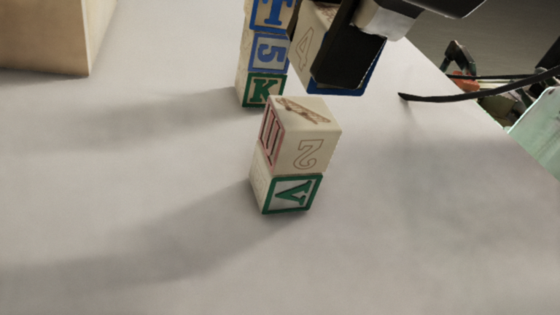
1. how far apart the letter block near 297,129 and the spot at 362,111
Use millimetres. Number only.
157
2. Distance of the letter block near 297,129 from camera < 120 mm? Reply YES or NO.
NO.
3. the spot at 24,153 further from lens than the spot at 92,110
Reply YES or NO.
NO.
4. Taking 280 mm as the threshold, is the spot at 507,125 beyond it from the camera? Reply YES or NO.
YES.
5. How much more remote from the camera is the spot at 362,111 than the spot at 14,61, in millimetres? Number only.
65
6. Work out how far the spot at 519,260 is from the camera's viewpoint. Use millimetres. Number only.
236
7. Distance of the spot at 254,254 from the lens, in millimetres? Number only.
196
8. Can you estimate how far the spot at 507,125 is from the spot at 254,254, in millimetres? Number only.
589
